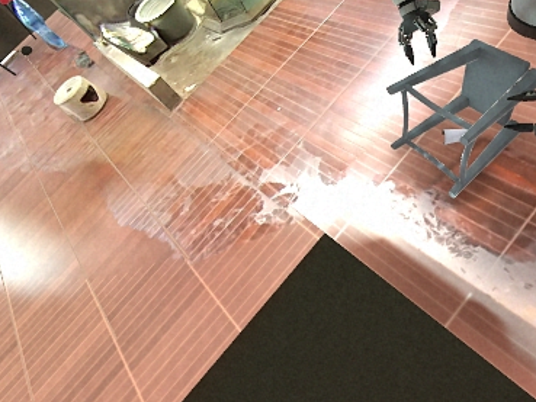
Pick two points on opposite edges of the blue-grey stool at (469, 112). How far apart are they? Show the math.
Physical size ≈ 34.9 cm
Opposite edges: (424, 67), (504, 147)
Apparent size = √((504 - 424)² + (147 - 67)²) = 113 px
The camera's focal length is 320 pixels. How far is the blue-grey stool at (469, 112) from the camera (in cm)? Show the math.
Distance from the camera = focal length × physical size / apparent size = 320 × 34.9 / 113 = 98.8 cm
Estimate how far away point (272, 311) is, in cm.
103.6
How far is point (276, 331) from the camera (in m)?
1.00
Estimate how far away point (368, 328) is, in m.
0.91
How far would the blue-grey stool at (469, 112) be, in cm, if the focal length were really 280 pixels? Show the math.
Distance from the camera = focal length × physical size / apparent size = 280 × 34.9 / 113 = 86.5 cm
